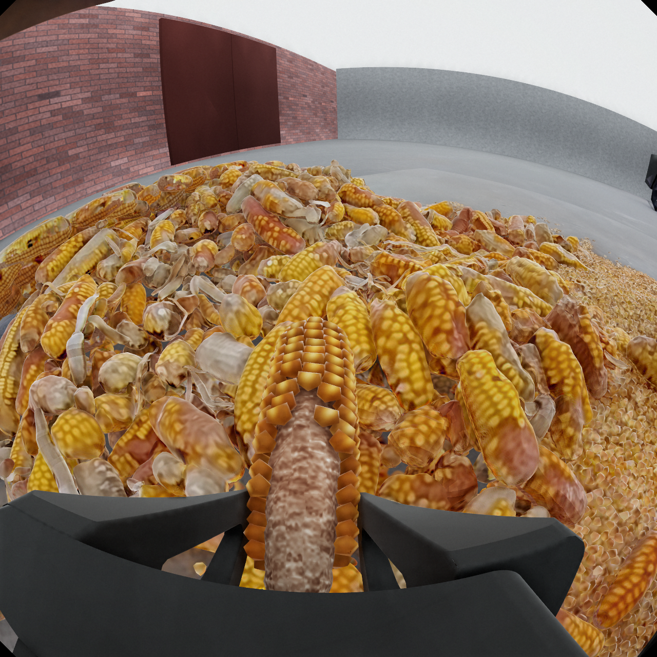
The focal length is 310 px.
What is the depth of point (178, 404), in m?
0.163
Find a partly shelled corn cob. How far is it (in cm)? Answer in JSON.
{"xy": [292, 425], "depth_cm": 10.0}
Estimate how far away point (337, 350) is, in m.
0.126
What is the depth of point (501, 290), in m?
0.250
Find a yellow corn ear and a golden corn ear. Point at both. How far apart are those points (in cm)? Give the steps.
Yellow corn ear: pixel (477, 373), depth ≈ 15.2 cm
Golden corn ear: pixel (413, 391), depth ≈ 19.0 cm
Offset across the image ≈ 2.9 cm
Depth offset = 19.0 - 15.2 = 3.8 cm
Distance = sqrt(offset across the image^2 + depth offset^2) = sqrt(2.9^2 + 3.8^2) = 4.8 cm
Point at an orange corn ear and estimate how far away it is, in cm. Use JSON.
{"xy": [433, 301], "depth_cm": 19.2}
